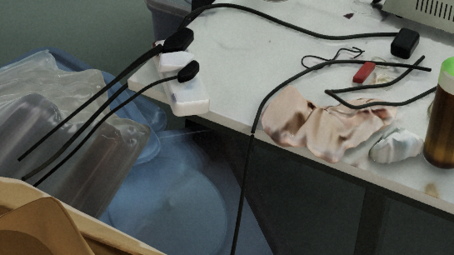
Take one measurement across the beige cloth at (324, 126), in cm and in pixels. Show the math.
Actual size ≈ 18.9 cm
Endpoints: (261, 114), (370, 136)
Size in pixels = sqrt((370 - 261)^2 + (136 - 114)^2) = 111 px
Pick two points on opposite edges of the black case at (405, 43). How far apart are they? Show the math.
Actual size ≈ 4.4 cm
Endpoints: (395, 37), (414, 49)
Size in pixels = sqrt((414 - 395)^2 + (49 - 37)^2) = 22 px
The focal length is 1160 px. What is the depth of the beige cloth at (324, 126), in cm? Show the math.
Depth = focal length * actual size / size in pixels = 1160 * 18.9 / 111 = 197.5 cm
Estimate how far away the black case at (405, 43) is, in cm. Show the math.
Depth = focal length * actual size / size in pixels = 1160 * 4.4 / 22 = 232.0 cm
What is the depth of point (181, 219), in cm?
252.2
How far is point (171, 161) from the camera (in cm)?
266.8
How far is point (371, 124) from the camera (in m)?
1.990
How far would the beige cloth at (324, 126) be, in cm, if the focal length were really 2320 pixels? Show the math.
Depth = focal length * actual size / size in pixels = 2320 * 18.9 / 111 = 395.0 cm
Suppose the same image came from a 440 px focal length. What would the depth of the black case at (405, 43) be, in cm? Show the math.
Depth = focal length * actual size / size in pixels = 440 * 4.4 / 22 = 88.0 cm
